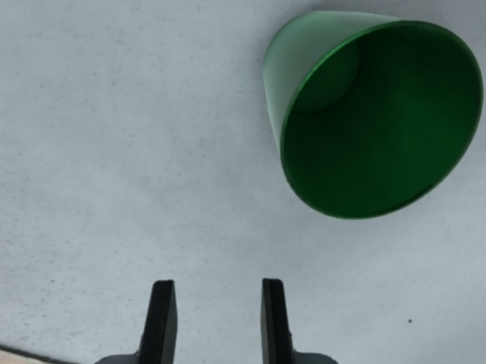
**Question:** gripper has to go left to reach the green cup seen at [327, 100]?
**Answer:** No.

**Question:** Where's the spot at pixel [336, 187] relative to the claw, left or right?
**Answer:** Relative to the gripper, the spot at pixel [336, 187] is on the right.

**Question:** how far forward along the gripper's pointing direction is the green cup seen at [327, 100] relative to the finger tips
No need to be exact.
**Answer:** Ignoring sideways offset, the green cup seen at [327, 100] is ahead of the fingertips along the gripper's axis by 13 cm.

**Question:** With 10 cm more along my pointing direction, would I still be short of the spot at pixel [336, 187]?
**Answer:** No.

